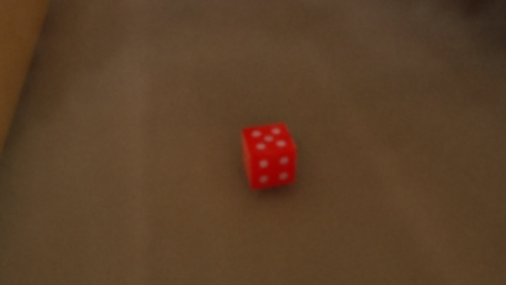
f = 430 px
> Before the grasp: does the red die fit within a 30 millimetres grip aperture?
yep
